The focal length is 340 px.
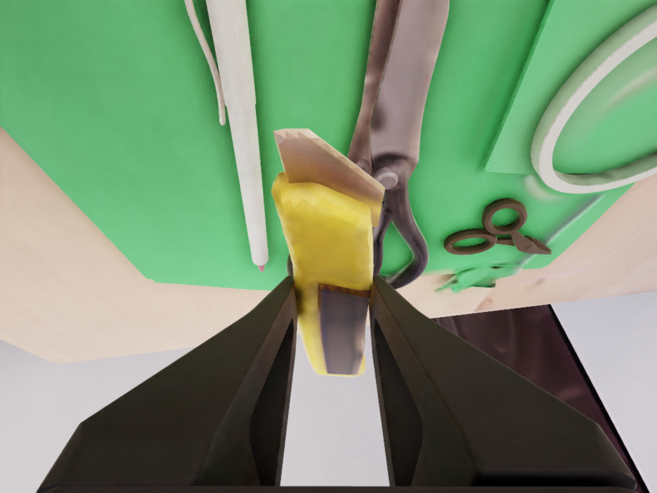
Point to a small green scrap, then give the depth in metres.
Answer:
[489, 273], 0.250 metres

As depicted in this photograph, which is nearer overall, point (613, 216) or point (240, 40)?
point (240, 40)

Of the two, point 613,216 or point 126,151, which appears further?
point 613,216

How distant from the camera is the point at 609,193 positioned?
189mm

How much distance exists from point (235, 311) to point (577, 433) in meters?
0.25

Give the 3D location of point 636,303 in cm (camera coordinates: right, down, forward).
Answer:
(36.6, 6.8, 40.5)

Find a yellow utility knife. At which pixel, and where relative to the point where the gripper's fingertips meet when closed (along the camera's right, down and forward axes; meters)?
(326, 220), offset (-0.002, -0.021, -0.044)

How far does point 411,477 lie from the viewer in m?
0.08

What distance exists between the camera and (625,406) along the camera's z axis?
17.02 inches

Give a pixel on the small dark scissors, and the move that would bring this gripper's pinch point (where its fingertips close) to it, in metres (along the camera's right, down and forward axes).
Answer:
[491, 237], offset (0.095, -0.020, 0.084)

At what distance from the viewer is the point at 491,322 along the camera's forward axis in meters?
0.81

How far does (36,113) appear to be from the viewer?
0.12 m

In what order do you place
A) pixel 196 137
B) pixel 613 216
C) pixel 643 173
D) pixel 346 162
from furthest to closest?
pixel 613 216
pixel 643 173
pixel 196 137
pixel 346 162

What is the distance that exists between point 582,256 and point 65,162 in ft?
1.07

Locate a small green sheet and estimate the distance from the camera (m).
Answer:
(584, 29), 0.111 m

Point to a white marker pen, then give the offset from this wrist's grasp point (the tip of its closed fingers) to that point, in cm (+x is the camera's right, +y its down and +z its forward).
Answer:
(247,153), offset (-3.2, -5.0, 1.0)

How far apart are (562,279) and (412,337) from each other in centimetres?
28.8

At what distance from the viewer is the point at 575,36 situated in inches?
4.44

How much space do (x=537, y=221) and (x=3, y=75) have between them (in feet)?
0.82

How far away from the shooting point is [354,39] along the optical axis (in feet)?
0.36

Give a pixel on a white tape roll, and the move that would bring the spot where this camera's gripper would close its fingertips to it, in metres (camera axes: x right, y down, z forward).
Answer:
(622, 45), offset (0.092, -0.079, -0.010)

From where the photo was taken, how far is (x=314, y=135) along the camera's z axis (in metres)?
0.07

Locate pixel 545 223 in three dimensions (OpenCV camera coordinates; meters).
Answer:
(0.132, -0.014, 0.206)
